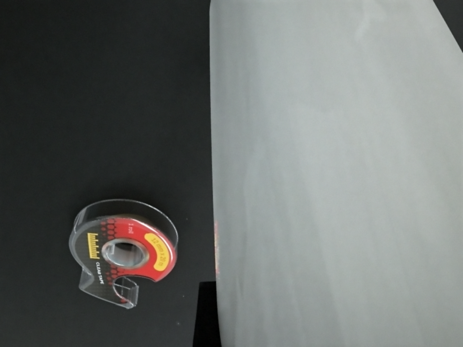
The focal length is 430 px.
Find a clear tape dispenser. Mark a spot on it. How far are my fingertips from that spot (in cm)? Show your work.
Where the fingertips would meet: pixel (237, 307), depth ≈ 11.8 cm
Clear tape dispenser: pixel (86, 240), depth ≈ 26.3 cm
Ahead = object depth − fingertip depth = 26.3 − 11.8 = 14.5 cm
Right of the fingertips ≈ -9.1 cm
Down from the fingertips ≈ 0.4 cm
Straight-line distance = √(ahead² + right² + down²) = √(14.5² + (-9.1)² + 0.4²) = 17.1 cm
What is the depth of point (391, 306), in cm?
6.9
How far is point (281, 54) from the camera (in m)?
0.100
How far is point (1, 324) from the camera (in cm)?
35.2
